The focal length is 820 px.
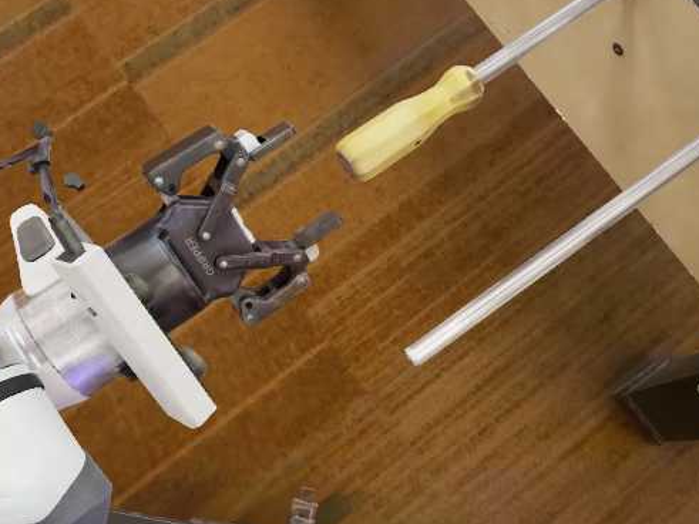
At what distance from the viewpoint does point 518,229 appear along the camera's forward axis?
148.7cm

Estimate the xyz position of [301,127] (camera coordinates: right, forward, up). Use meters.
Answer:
(-0.090, 1.524, 0.250)

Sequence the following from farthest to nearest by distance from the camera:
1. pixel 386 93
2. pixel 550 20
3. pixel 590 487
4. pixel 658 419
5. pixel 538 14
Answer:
pixel 386 93
pixel 590 487
pixel 658 419
pixel 538 14
pixel 550 20

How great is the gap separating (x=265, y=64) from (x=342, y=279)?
440 millimetres

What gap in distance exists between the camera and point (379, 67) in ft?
5.10

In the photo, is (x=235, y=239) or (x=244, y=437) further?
(x=244, y=437)

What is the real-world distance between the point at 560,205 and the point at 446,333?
96.3 centimetres

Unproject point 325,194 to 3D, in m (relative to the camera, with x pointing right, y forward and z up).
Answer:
(-0.044, 1.494, 0.123)

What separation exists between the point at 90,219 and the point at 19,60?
1.137 feet

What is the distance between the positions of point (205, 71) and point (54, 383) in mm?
1108

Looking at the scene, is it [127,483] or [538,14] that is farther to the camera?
[127,483]

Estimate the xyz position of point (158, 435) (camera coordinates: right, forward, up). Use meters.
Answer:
(-0.323, 1.389, -0.293)

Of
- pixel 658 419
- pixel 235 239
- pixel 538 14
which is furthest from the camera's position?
pixel 658 419

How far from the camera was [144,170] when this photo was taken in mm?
552

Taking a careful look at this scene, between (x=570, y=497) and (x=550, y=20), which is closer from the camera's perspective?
(x=550, y=20)

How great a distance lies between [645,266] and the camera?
4.843 ft

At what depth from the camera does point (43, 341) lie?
0.52 m

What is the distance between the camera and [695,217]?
81.8 centimetres

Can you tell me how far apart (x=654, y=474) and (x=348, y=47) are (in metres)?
0.94

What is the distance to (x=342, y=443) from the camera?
4.569 ft

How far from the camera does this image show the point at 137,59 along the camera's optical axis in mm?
1548

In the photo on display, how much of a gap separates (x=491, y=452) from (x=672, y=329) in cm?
39.2

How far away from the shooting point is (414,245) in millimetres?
1476
